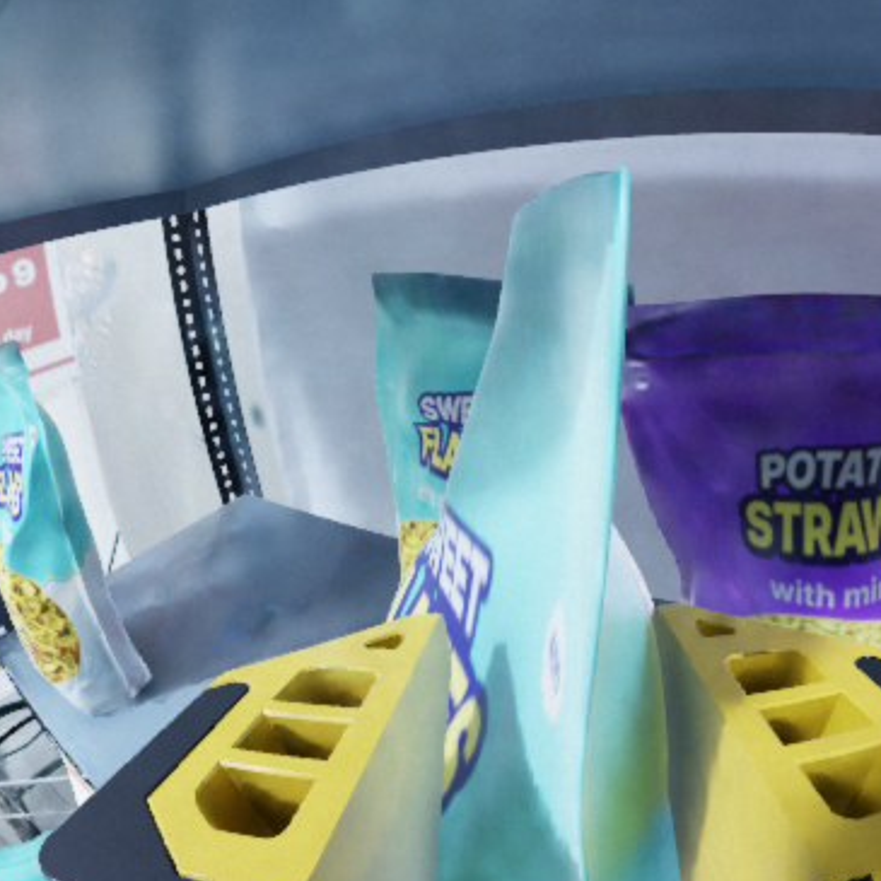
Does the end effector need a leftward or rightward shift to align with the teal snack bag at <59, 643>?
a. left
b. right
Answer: a.
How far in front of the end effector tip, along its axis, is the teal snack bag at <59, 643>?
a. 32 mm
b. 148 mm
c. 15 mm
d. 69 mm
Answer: b.
